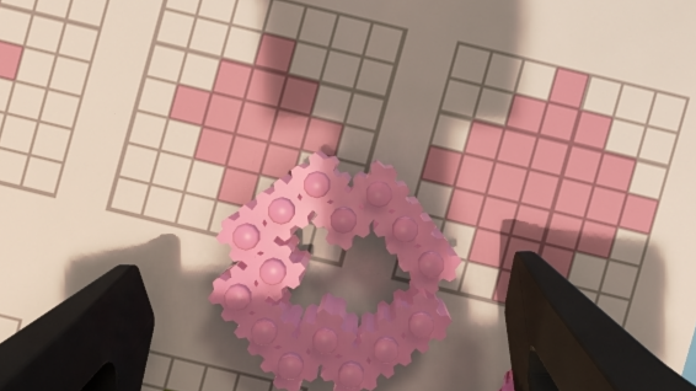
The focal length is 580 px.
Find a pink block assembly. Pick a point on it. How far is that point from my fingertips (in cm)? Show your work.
Where the fingertips would meet: pixel (326, 285), depth ≈ 9.5 cm
Pink block assembly: pixel (268, 327), depth ≈ 9.6 cm
Ahead = object depth - fingertip depth = 9.6 - 9.5 = 0.1 cm
Right of the fingertips ≈ -1.0 cm
Down from the fingertips ≈ 0.7 cm
Distance = sqrt(ahead^2 + right^2 + down^2) = sqrt(0.1^2 + (-1.0)^2 + 0.7^2) = 1.2 cm
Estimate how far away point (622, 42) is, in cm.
10.5
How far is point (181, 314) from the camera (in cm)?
10.9
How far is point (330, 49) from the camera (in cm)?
10.5
